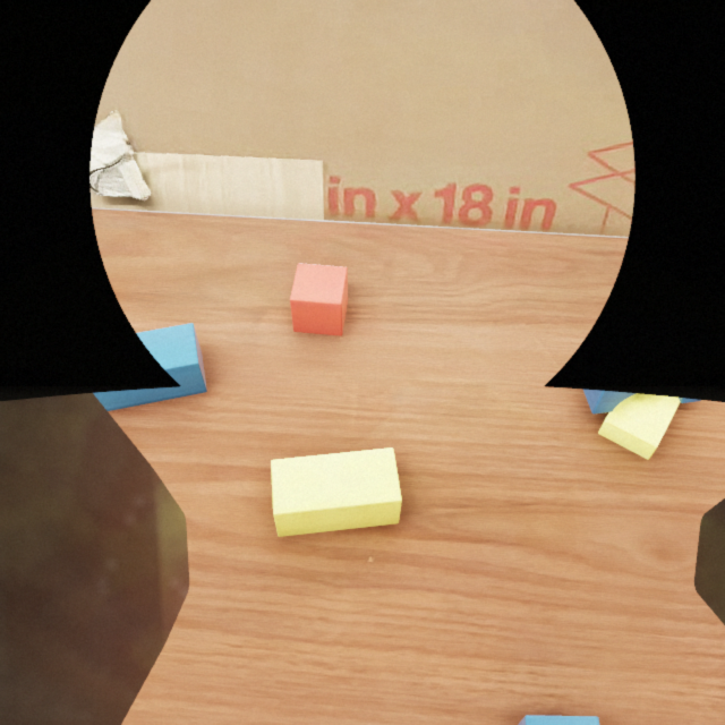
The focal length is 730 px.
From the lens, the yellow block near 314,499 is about 34 centimeters away.
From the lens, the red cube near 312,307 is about 41 centimeters away.
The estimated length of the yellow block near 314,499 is 6 centimeters.
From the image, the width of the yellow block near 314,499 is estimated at 4 centimeters.
